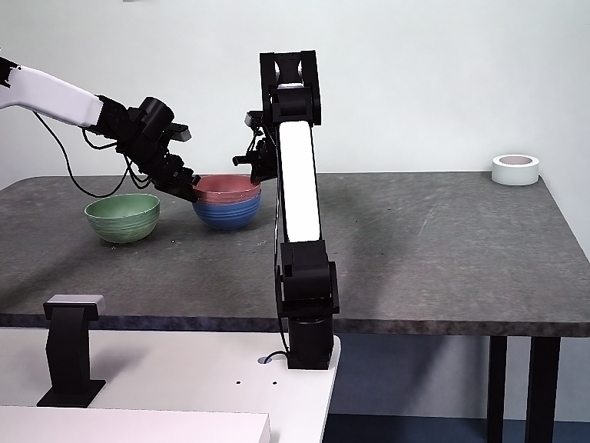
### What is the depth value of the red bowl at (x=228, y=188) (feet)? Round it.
5 ft

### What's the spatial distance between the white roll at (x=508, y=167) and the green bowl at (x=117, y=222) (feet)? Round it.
3 ft

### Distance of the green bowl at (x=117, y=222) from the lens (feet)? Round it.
4 ft

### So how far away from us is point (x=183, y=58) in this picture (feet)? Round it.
6 ft

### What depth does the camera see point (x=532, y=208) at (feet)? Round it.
5 ft

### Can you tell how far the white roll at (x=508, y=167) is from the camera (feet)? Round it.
5 ft

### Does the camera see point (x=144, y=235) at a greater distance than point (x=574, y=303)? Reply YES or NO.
YES

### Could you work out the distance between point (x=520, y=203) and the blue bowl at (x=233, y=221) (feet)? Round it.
2 ft

